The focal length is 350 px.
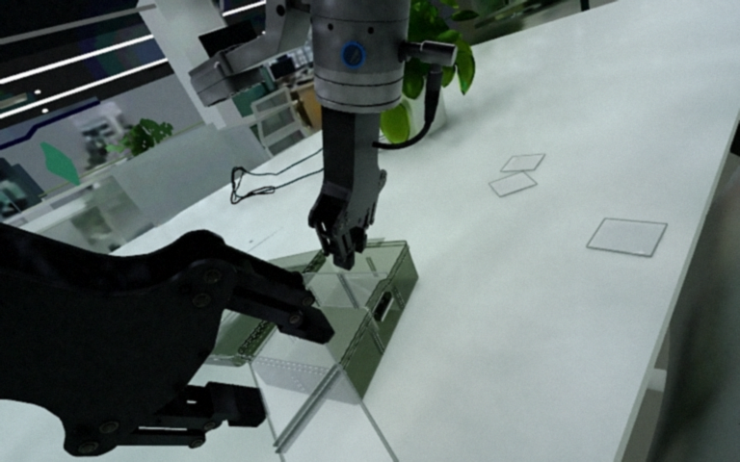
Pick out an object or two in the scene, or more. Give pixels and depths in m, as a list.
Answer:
- short clear divider (530, 163): 0.503 m

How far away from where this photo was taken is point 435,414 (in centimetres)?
24.6

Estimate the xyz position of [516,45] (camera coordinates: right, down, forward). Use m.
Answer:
(0.561, -0.708, 1.351)

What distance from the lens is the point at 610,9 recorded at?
4.158ft

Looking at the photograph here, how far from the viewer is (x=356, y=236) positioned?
1.069 feet

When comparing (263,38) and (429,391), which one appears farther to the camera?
(429,391)

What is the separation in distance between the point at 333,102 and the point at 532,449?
0.24 meters

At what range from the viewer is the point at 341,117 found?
227 mm

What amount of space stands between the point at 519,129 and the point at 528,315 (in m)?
0.44

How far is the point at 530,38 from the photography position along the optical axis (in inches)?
54.45

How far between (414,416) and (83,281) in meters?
0.22

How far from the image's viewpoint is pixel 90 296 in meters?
0.10

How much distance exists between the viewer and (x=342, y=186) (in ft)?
0.84

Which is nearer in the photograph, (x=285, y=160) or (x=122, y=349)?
(x=122, y=349)

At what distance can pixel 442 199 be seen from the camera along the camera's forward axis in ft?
1.68

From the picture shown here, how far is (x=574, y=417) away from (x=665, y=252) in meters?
0.17

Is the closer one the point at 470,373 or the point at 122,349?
the point at 122,349

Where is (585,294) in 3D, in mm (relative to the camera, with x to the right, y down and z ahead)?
(172, 50, 283)
